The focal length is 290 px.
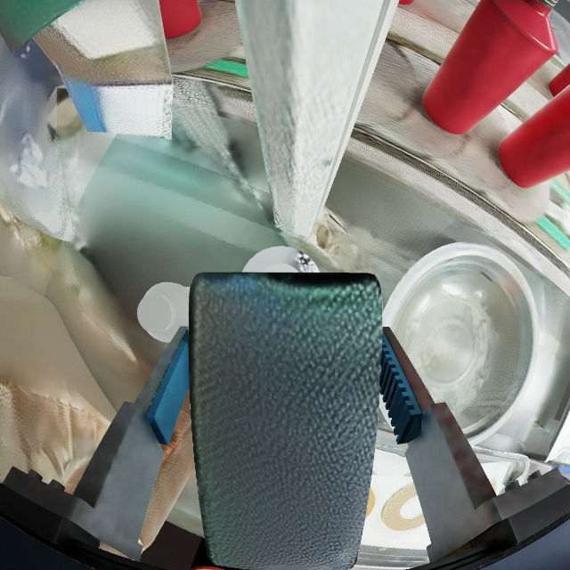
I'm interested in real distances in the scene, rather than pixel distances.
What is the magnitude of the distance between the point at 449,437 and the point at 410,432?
20 mm

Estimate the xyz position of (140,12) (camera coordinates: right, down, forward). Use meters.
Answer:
(-0.050, -0.095, 0.059)

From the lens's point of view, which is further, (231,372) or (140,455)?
(231,372)

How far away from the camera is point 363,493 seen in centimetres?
10.2

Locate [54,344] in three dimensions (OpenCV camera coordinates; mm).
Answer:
(-248, 64, 237)

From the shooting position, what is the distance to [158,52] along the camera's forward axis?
8.0 cm

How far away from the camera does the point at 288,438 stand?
105 mm

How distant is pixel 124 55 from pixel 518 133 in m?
0.370

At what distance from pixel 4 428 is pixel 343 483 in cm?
28.0

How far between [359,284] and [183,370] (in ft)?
0.246

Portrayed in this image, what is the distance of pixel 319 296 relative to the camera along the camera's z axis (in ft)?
0.354

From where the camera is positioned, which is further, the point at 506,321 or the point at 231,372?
the point at 506,321

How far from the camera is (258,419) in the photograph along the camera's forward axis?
0.345 ft

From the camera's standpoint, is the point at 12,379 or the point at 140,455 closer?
the point at 140,455

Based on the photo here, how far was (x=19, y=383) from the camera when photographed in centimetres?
17.8

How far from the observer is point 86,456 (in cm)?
22.5

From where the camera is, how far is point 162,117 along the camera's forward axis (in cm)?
14.0
